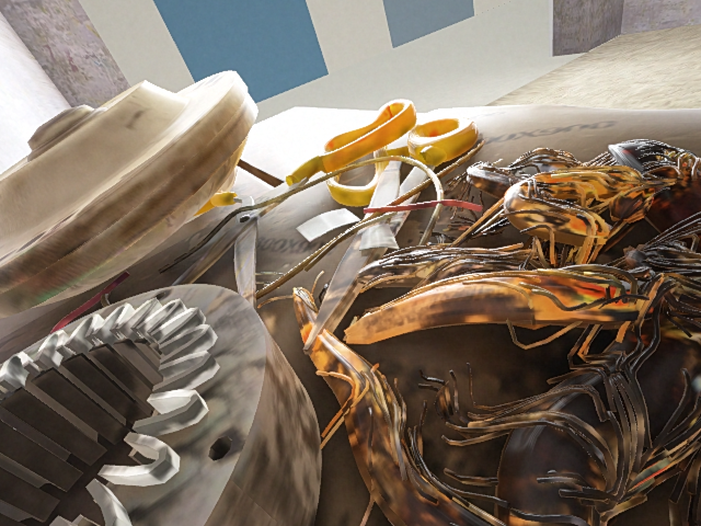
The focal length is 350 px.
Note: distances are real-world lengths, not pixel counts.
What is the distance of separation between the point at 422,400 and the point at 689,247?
7.4cm

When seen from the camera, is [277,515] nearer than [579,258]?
Yes

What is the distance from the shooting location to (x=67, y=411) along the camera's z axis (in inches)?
3.97

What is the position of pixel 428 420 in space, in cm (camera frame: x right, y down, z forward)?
(1.8, 3.6, 8.1)

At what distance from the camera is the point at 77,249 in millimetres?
150

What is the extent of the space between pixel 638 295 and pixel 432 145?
0.460 ft

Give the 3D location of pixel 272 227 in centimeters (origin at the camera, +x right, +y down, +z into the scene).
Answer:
(-4.3, -2.0, 19.6)

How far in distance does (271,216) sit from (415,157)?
0.091m

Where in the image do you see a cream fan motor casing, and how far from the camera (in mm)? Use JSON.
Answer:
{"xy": [78, 173], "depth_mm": 170}

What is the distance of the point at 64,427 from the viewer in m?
0.093

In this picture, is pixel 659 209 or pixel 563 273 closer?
pixel 563 273

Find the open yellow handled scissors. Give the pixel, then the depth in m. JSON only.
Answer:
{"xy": [376, 137], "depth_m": 0.204}

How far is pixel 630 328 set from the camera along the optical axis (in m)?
0.066

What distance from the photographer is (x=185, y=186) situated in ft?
0.542

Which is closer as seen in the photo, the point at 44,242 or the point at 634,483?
the point at 634,483

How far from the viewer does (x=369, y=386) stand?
0.269 feet

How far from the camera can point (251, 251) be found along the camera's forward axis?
0.160 m

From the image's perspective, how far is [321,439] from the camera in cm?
8.5
